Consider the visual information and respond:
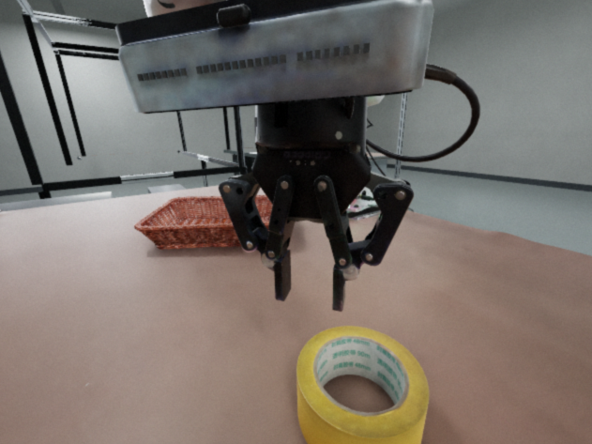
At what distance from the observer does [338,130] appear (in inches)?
5.89

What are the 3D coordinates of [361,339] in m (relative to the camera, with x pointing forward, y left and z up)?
(0.268, -0.066, -0.117)

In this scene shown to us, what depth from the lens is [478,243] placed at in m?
0.599

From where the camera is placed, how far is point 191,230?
0.569 m

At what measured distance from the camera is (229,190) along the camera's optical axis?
199 millimetres

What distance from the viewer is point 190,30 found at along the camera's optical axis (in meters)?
0.095

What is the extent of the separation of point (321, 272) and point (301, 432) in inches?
10.93

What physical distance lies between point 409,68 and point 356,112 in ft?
0.246

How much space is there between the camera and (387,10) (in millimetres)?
75

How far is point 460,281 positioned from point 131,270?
596 millimetres

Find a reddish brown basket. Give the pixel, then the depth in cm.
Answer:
[183,231], 57.7 cm

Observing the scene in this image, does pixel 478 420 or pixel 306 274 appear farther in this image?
pixel 306 274

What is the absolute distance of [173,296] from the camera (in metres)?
0.432

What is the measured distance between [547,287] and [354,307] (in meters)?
0.321

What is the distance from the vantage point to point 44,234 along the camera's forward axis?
0.720 m

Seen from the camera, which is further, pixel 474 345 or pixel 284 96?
pixel 474 345

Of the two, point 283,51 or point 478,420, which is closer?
point 283,51

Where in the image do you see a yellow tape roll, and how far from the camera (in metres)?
(338, 343), 0.269 metres

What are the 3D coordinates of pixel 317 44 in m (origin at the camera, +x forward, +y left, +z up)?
(0.084, -0.007, 0.055)
